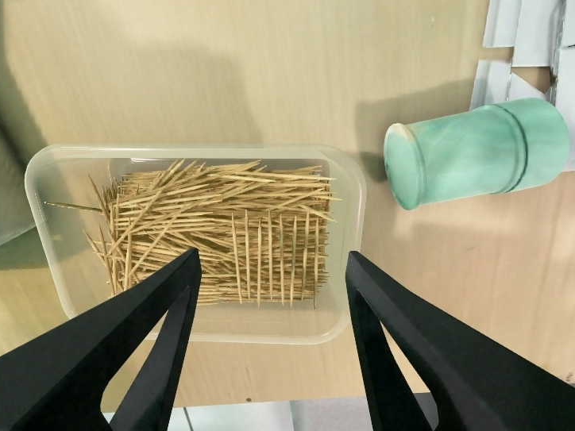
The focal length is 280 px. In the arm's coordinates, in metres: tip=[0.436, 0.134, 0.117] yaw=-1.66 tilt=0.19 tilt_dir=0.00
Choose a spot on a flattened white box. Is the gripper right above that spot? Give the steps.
Flattened white box: at (543, 8)
Going straight down, the gripper lands at: (276, 207)
Gap right in the image ≈ 0.140 m
Gap up in the image ≈ 0.107 m
Image right, in the arm's axes = (cos(yaw), sin(yaw)) = (cos(-1.66), sin(-1.66)) = (-0.089, -0.996)
Image up, in the arm's axes = (-sin(yaw), cos(yaw)) = (0.996, -0.089)
Move = gap right × image right + gap up × image up = 0.140 × (-0.089, -0.996) + 0.107 × (0.996, -0.089) = (0.094, -0.149) m
Target = tip + move = (0.436, 0.134) + (0.094, -0.149) = (0.530, -0.015) m
Distance to move = √(0.094² + (-0.149)²) = 0.176 m
Lined up (within 0.02 m)? 0.176 ≥ 0.02, so no
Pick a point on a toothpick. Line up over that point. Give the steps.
Toothpick: at (316, 279)
Going straight down, the gripper lands at: (276, 207)
Gap right in the image ≈ 0.025 m
Gap up in the image ≈ -0.042 m
Image right, in the arm's axes = (cos(yaw), sin(yaw)) = (cos(-1.66), sin(-1.66)) = (-0.089, -0.996)
Image up, in the arm's axes = (-sin(yaw), cos(yaw)) = (0.996, -0.089)
Move = gap right × image right + gap up × image up = 0.025 × (-0.089, -0.996) + (-0.042) × (0.996, -0.089) = (-0.044, -0.021) m
Target = tip + move = (0.436, 0.134) + (-0.044, -0.021) = (0.392, 0.113) m
Distance to move = √((-0.044)² + (-0.021)²) = 0.049 m
Lined up already (within 0.02 m)? 0.049 ≥ 0.02, so no
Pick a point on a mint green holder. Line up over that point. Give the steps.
Mint green holder: at (461, 148)
Going straight down, the gripper lands at: (276, 207)
Gap right in the image ≈ 0.089 m
Gap up in the image ≈ 0.039 m
Image right, in the arm's axes = (cos(yaw), sin(yaw)) = (cos(-1.66), sin(-1.66)) = (-0.089, -0.996)
Image up, in the arm's axes = (-sin(yaw), cos(yaw)) = (0.996, -0.089)
Move = gap right × image right + gap up × image up = 0.089 × (-0.089, -0.996) + 0.039 × (0.996, -0.089) = (0.031, -0.092) m
Target = tip + move = (0.436, 0.134) + (0.031, -0.092) = (0.467, 0.042) m
Distance to move = √(0.031² + (-0.092)²) = 0.097 m
Lined up already (within 0.02 m)? 0.097 ≥ 0.02, so no
